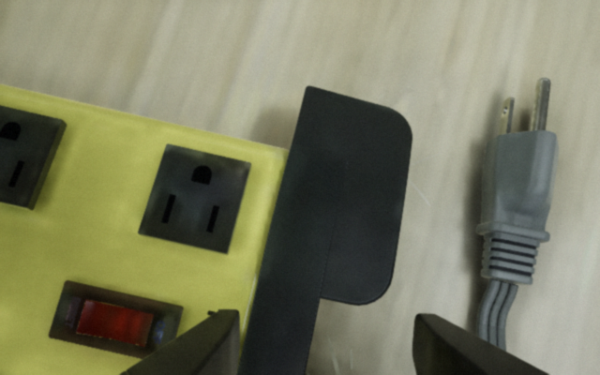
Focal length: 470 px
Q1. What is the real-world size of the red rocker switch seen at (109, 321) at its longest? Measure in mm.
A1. I'd guess 18 millimeters.

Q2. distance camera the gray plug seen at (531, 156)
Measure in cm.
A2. Roughly 15.9 centimeters.

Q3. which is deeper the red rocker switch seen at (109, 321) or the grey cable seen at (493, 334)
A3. That's the grey cable.

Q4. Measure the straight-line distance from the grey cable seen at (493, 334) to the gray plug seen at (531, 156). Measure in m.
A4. It's about 0.063 meters.

